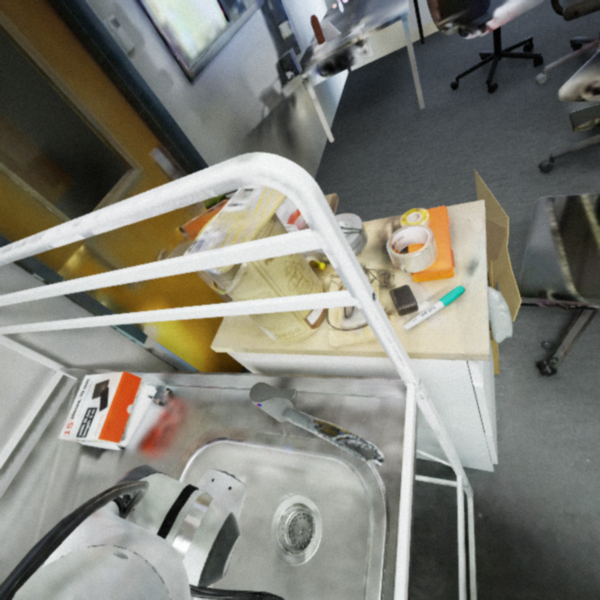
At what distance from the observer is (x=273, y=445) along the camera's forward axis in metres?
0.640

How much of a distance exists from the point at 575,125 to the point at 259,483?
4.912 feet

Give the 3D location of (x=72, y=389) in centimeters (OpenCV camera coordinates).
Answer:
(-74.8, 29.4, 109.9)

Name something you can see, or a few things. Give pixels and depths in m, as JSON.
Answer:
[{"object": "orange case", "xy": [442, 258], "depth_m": 0.682}, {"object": "white box", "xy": [138, 409], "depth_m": 0.857}, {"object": "sink strainer", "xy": [301, 532], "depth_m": 0.692}]

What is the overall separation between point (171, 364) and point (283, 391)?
1.073 m

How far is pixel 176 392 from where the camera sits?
33.84 inches

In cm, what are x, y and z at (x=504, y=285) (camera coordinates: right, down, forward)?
(71.1, -5.0, 116.0)

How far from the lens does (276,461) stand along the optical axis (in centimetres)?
71.3

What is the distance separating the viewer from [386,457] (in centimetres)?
53.8

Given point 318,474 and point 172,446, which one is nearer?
point 318,474

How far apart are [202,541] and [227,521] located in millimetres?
36

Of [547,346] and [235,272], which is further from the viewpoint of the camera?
[547,346]

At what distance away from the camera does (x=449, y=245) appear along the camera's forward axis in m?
0.695

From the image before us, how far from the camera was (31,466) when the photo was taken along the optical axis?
953mm

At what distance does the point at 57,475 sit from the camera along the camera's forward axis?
87.7 cm

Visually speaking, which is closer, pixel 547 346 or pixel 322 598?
pixel 322 598

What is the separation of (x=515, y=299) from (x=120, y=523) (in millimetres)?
1149

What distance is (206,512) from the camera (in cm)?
42.5
